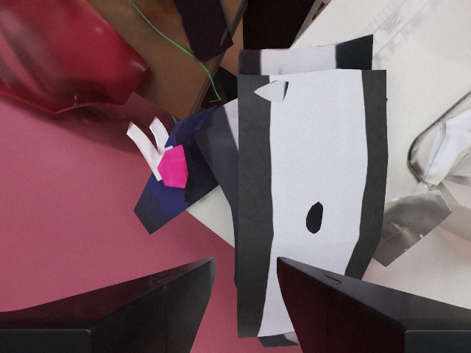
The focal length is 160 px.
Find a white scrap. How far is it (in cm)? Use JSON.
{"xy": [458, 148], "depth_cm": 11.6}
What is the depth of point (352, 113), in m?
0.10
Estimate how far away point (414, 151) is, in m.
0.12
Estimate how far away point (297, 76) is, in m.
0.10
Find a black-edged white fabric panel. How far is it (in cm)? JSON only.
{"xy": [291, 148], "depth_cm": 10.0}
